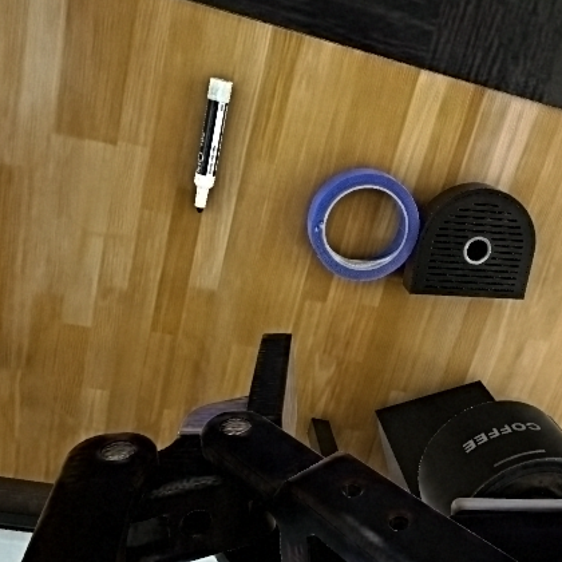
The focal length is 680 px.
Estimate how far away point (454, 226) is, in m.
0.64
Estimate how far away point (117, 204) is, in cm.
60.1
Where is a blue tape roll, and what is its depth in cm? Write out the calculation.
Location: (315, 232)
Opposite edges: (323, 185), (401, 263)
Apparent span = √((401 - 323)² + (263 - 185)²) = 110 px
Real span ≈ 10.5 cm
Depth = focal length × real span / apparent span = 680 × 10.5 / 110 = 64.9 cm
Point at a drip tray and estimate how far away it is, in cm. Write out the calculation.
Location: (423, 266)
Opposite edges: (472, 292), (477, 192)
Apparent span = √((477 - 472)² + (292 - 192)²) = 100 px
Real span ≈ 10.0 cm
Depth = focal length × real span / apparent span = 680 × 10.0 / 100 = 68.0 cm
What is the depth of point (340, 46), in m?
0.59
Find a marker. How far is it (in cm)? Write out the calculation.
Location: (209, 170)
Opposite edges: (199, 212), (221, 79)
Apparent span = √((221 - 199)² + (212 - 79)²) = 135 px
Real span ≈ 11.6 cm
Depth = focal length × real span / apparent span = 680 × 11.6 / 135 = 58.4 cm
